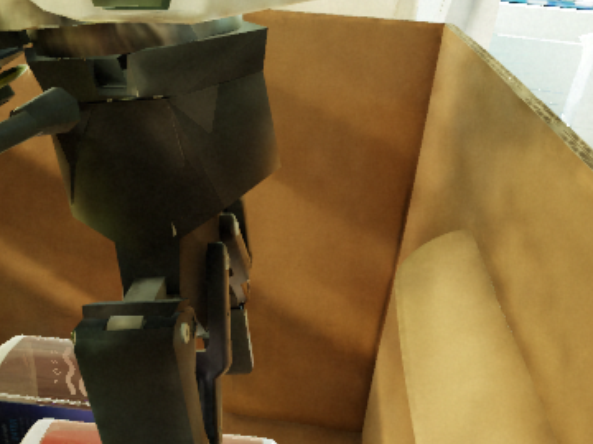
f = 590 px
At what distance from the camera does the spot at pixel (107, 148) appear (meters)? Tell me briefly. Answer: Somewhere near 0.159 m.
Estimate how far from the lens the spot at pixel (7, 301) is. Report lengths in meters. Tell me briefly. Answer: Roughly 0.364 m.
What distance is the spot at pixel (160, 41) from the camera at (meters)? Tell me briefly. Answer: Around 0.151 m.
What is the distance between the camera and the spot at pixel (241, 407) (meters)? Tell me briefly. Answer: 0.388 m.
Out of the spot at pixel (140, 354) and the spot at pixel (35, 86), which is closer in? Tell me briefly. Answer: It's the spot at pixel (140, 354).
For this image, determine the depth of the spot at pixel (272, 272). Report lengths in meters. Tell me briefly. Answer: Its depth is about 0.336 m.
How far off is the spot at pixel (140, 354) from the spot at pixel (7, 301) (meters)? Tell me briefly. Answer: About 0.265 m.
